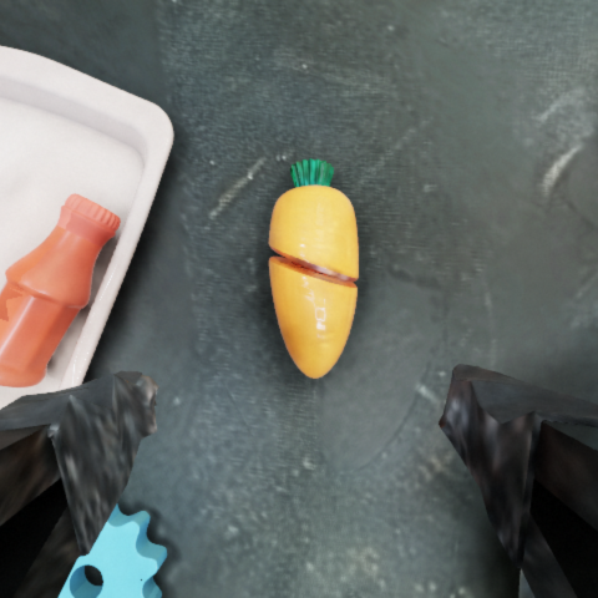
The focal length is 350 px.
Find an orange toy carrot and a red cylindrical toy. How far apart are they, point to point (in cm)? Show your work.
Orange toy carrot: at (299, 217), depth ≈ 12.4 cm
Red cylindrical toy: at (20, 315), depth ≈ 12.5 cm
Gap in the image plane ≈ 10.5 cm
Depth gap = 12.5 - 12.4 = 0.1 cm
Total distance = √(gap in the image plane² + depth gap²) = √(10.5² + 0.1²) = 10.5 cm
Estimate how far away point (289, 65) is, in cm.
16.9
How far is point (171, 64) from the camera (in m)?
0.17
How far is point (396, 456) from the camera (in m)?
0.14
